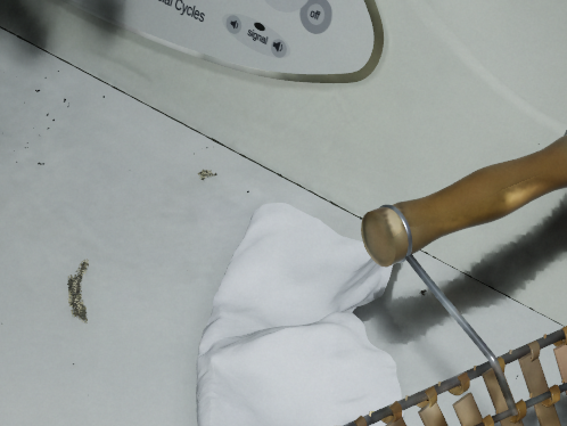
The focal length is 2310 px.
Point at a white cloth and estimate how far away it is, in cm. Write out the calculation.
Location: (274, 379)
Edges: (199, 341), (365, 330)
Size in the image = √((365 − 199)² + (341 − 330)²) = 166 px
Actual size ≈ 7.3 cm
Distance from the camera = focal length × actual size ÷ size in the image = 2310 × 7.3 ÷ 166 = 101.6 cm
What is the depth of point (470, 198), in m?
0.870
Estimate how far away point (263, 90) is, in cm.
110.9
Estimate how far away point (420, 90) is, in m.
1.053
